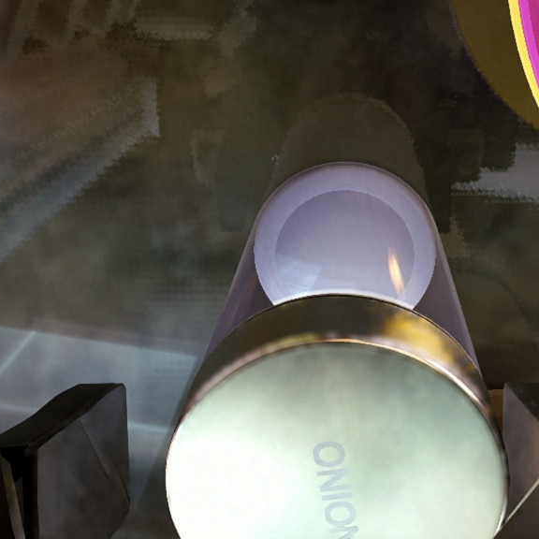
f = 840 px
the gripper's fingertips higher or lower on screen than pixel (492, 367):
lower
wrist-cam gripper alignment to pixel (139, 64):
left: 0.039m / up: 0.068m
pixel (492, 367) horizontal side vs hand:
right
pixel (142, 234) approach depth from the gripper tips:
0.057m
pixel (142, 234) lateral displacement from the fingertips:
left: 0.041m
